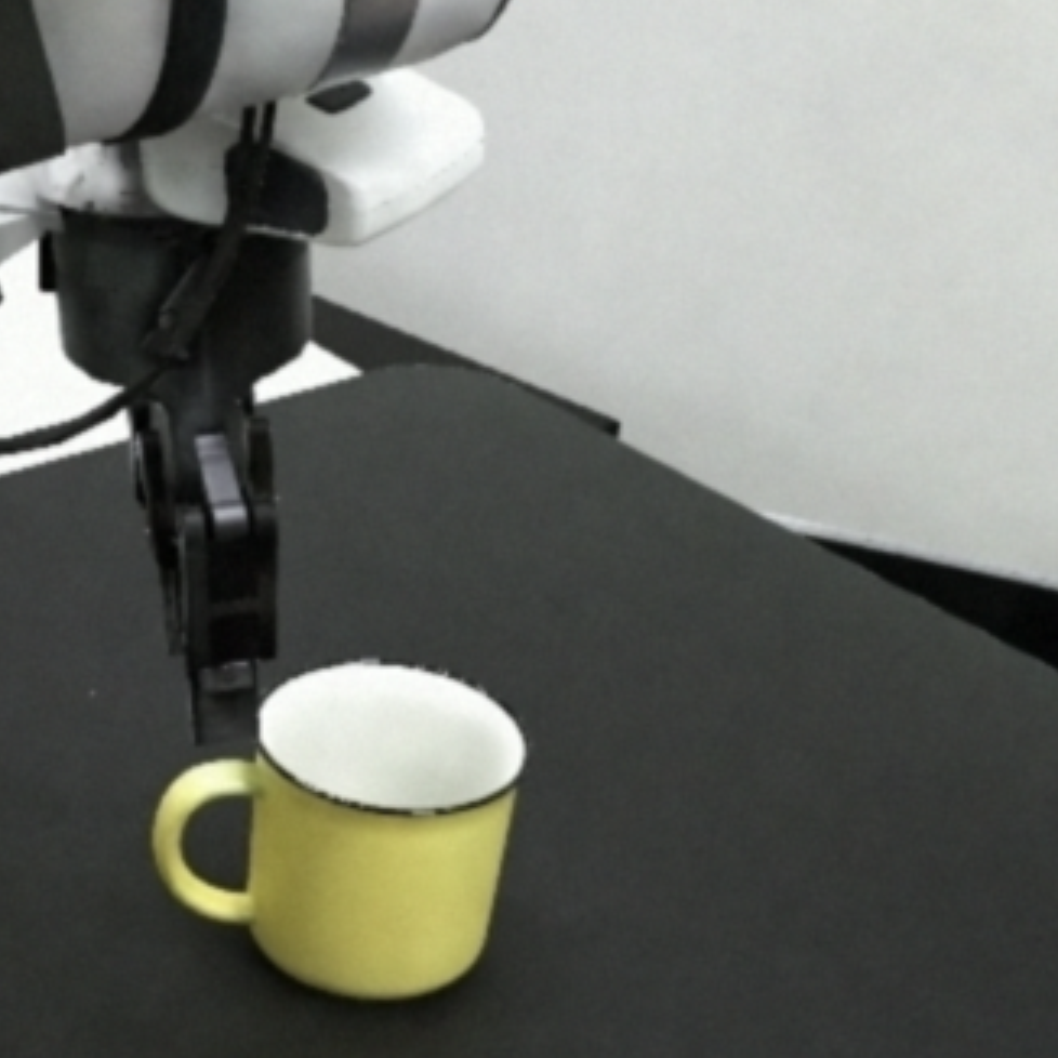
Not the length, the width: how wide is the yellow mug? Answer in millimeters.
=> 112 millimetres
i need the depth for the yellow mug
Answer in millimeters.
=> 894 millimetres
